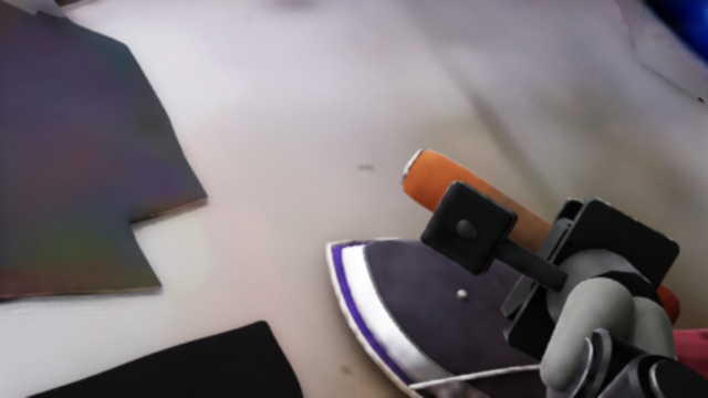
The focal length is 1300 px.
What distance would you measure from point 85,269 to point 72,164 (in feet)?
0.280

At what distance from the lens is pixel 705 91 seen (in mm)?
1259

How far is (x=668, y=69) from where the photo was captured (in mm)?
1265

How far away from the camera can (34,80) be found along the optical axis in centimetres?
97.3

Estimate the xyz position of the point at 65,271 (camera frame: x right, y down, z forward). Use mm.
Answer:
(-195, 49, 880)

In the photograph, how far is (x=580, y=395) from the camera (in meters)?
0.662

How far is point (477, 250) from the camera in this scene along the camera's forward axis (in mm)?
745

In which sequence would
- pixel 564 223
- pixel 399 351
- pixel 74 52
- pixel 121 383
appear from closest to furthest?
pixel 564 223, pixel 121 383, pixel 399 351, pixel 74 52

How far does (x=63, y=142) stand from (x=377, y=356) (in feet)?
0.900

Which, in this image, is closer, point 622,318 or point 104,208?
point 622,318

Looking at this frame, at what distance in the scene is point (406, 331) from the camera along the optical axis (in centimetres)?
89.4

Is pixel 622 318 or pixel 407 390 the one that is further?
pixel 407 390

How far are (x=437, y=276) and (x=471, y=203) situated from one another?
0.160 metres

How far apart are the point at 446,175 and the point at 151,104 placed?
28.5cm

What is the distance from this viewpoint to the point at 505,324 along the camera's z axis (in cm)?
88.6

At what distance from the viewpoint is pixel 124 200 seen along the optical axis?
0.932 meters

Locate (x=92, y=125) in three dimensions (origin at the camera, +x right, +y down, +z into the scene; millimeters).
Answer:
(-194, -54, 963)

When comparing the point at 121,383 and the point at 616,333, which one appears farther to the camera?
the point at 121,383

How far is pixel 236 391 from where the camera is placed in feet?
2.808

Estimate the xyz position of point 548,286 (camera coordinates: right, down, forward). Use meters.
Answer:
(0.112, 0.051, 0.748)

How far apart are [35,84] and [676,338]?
19.59 inches

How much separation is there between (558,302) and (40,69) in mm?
455

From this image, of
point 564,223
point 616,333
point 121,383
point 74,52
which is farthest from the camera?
point 74,52
